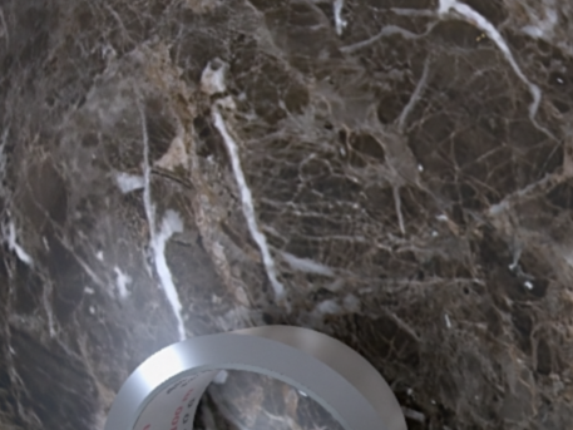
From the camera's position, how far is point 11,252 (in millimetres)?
215

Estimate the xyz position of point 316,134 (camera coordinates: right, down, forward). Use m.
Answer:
(0.011, -0.031, 0.185)

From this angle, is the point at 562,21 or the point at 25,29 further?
the point at 25,29

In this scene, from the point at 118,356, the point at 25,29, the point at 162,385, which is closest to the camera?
the point at 162,385

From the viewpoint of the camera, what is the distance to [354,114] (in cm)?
18.3

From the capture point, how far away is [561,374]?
0.482ft

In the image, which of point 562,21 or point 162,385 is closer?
point 162,385

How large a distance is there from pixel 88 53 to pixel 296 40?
0.108m

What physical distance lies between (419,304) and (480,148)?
6.3cm

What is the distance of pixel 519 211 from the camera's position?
16.1 centimetres

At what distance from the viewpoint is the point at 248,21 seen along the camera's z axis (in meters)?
0.203

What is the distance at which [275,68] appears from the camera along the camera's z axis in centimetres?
19.5

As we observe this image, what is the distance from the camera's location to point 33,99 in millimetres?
228

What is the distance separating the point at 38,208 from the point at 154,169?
67 mm

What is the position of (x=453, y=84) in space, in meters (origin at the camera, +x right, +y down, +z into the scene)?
(0.063, -0.052, 0.176)

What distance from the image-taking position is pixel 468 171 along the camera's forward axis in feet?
0.553

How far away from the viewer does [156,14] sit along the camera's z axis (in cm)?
21.7

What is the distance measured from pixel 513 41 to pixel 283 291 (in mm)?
135

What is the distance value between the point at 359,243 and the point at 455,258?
0.035m

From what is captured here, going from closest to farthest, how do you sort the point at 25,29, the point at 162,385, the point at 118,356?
the point at 162,385
the point at 118,356
the point at 25,29

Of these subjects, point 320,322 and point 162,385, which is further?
point 320,322

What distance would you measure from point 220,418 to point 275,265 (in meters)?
0.063

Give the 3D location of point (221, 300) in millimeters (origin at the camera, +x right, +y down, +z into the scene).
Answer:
(-25, 32, 183)
